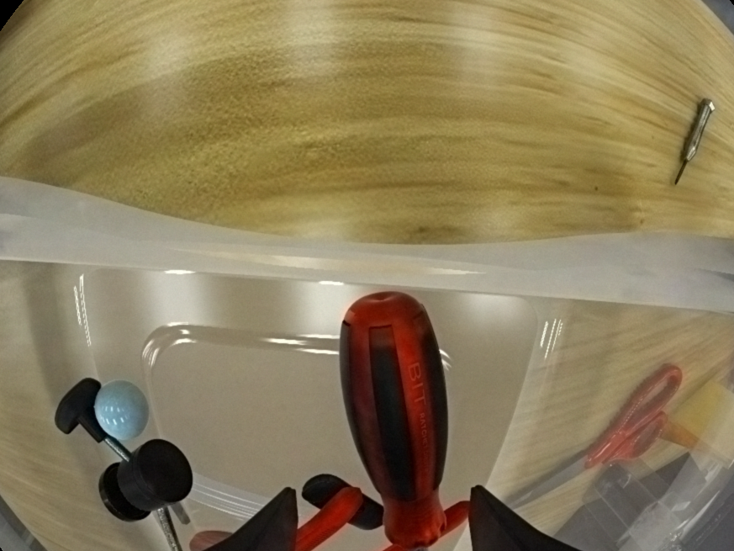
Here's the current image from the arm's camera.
**How far does the camera sit from the threaded rod near (x=161, y=514)? A rough figure will do.**
11 cm

**How far does the camera sit from the small light blue ball near (x=131, y=410)? A rough figure will do.**
9 cm

**How far does the camera sit from the red handled pliers near (x=350, y=495)? A rough figure will do.**
10 cm

**How far does the camera sit from the spot at (x=289, y=513)? A rough figure will do.**
6 cm

